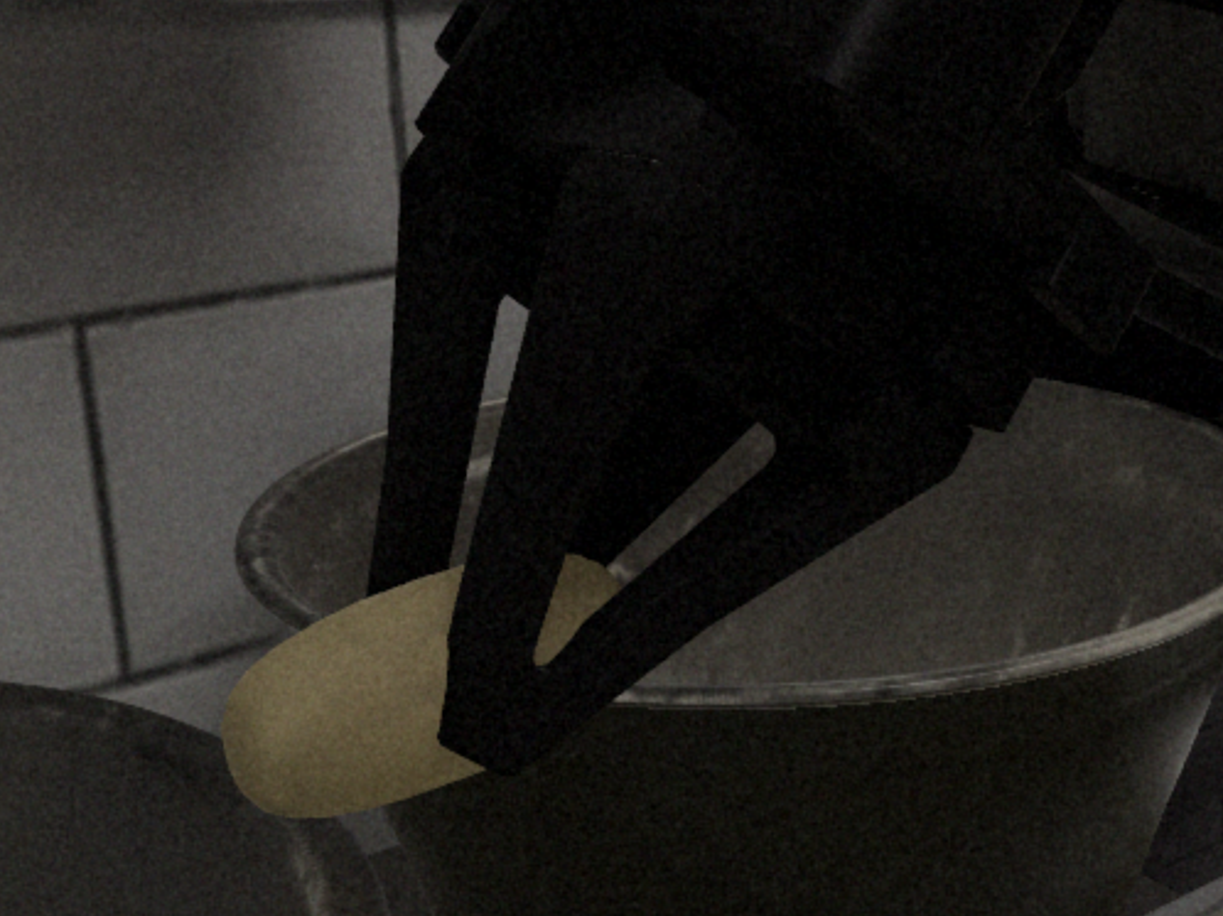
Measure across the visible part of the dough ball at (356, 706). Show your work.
True span ≈ 3.0 cm
Edge pixels: (224, 751), (446, 677)
Apparent span = √((446 - 224)² + (751 - 677)²) = 234 px
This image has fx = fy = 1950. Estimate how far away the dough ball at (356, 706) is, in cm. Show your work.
Depth = focal length × true span / apparent span = 1950 × 3.0 / 234 = 25.0 cm
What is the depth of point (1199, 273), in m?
0.51
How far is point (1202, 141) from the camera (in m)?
0.40
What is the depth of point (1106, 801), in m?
0.43
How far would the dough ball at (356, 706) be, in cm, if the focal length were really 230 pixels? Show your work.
Depth = focal length × true span / apparent span = 230 × 3.0 / 234 = 2.9 cm
